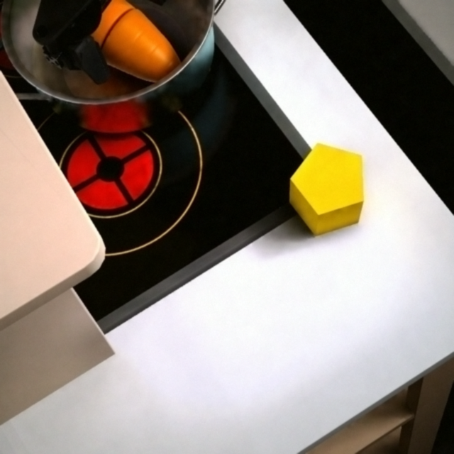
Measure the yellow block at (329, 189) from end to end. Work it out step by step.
Real size ≈ 4.0 cm
Edges: (290, 189), (363, 189)
Apparent size = 363 - 290 = 73 px
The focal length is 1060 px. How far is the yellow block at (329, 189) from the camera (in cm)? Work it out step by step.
Depth = focal length * real size / apparent size = 1060 * 4.0 / 73 = 58.1 cm
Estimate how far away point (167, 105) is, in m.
0.602
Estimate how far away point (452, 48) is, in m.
0.767
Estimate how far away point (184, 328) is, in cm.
57.8
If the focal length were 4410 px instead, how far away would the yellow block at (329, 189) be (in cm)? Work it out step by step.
Depth = focal length * real size / apparent size = 4410 * 4.0 / 73 = 241.6 cm
